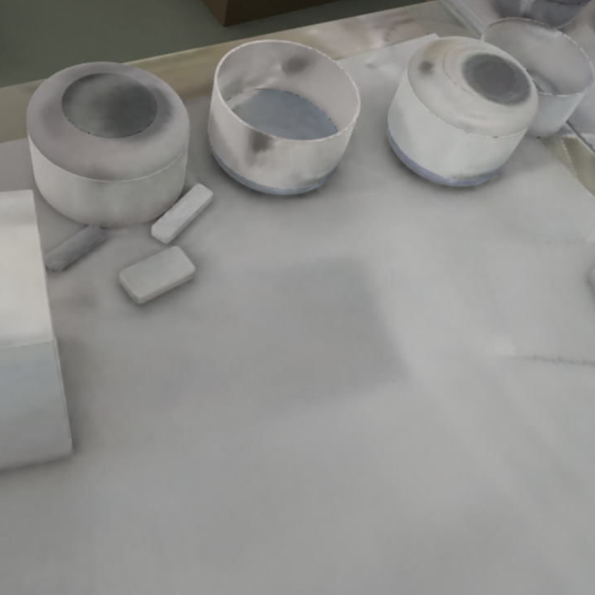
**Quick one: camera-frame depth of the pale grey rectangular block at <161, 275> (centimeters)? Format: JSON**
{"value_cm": 60.0}

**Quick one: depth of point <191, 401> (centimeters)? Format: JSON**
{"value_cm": 55.8}

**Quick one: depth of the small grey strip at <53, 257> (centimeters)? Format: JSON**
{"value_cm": 59.7}

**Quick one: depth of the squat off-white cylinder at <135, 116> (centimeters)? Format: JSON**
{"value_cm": 59.9}

